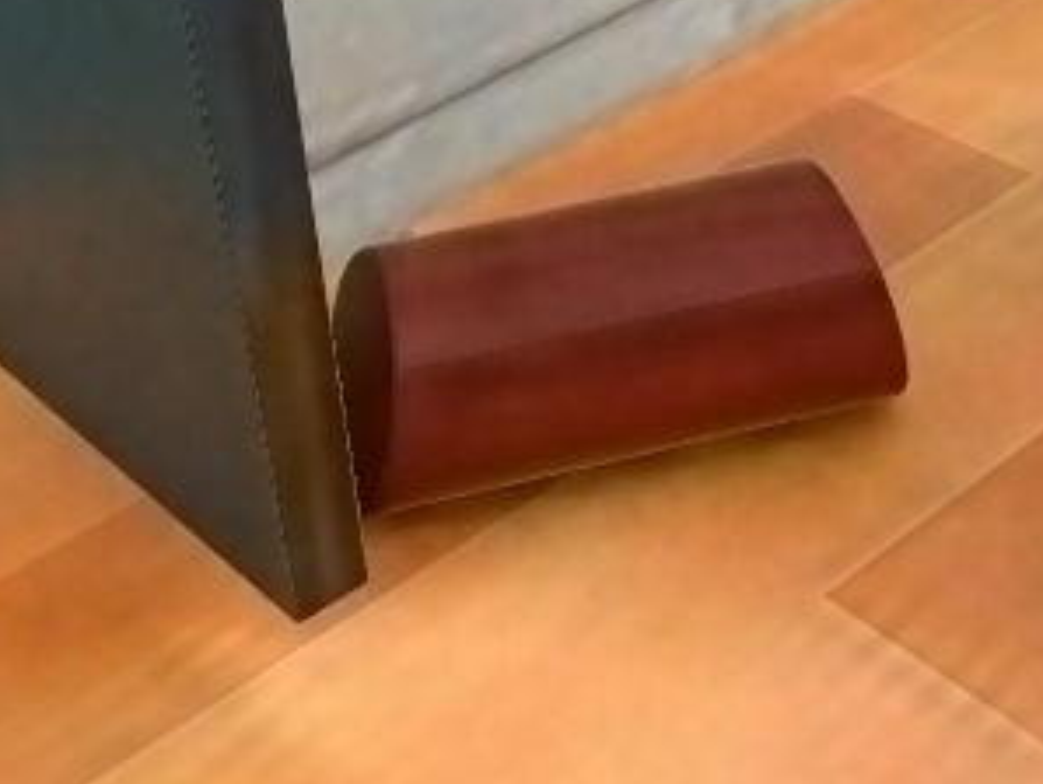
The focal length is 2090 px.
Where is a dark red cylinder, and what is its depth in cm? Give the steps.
Position in the image: (733, 274)
Opposite edges: (581, 201), (638, 454)
Size in pixels = √((638 − 581)² + (454 − 201)²) = 259 px
True size ≈ 2.7 cm
Distance = focal length × true size / size in pixels = 2090 × 2.7 / 259 = 21.8 cm
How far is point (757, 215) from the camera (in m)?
0.214
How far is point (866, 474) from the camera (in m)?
0.219
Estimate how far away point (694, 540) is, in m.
0.213
